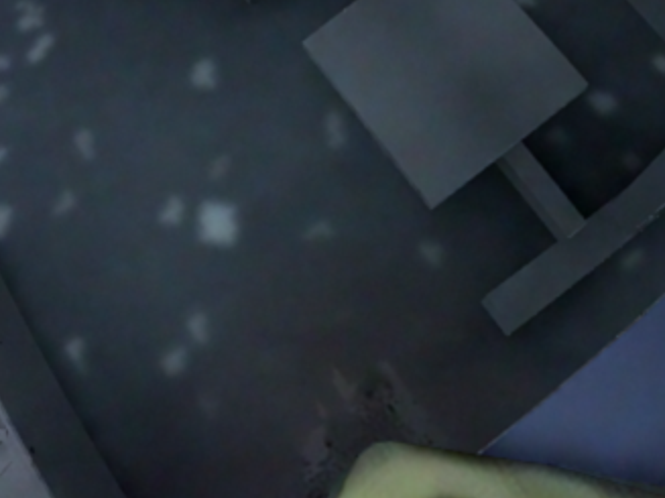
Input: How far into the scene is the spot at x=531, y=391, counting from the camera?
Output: approximately 32.1 in
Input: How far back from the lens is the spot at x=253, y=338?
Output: approximately 33.1 in
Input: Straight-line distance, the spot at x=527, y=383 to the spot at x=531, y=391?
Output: approximately 0.4 in
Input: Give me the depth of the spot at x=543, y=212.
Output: approximately 32.2 in
